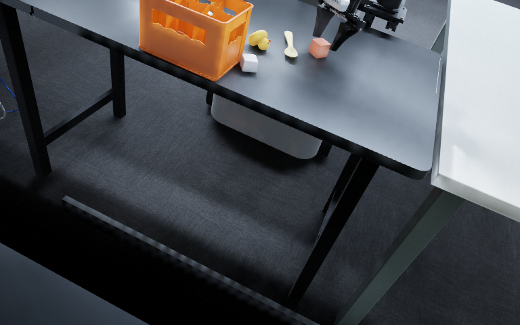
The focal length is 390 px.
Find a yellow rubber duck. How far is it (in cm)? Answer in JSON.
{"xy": [263, 40], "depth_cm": 91.9}
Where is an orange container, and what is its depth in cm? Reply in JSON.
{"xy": [217, 44], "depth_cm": 73.8}
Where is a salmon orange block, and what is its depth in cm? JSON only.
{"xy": [321, 51], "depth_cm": 96.1}
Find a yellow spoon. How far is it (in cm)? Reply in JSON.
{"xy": [288, 35], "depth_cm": 101.3}
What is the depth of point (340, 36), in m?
0.913
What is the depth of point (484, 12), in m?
1.538
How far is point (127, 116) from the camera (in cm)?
177.5
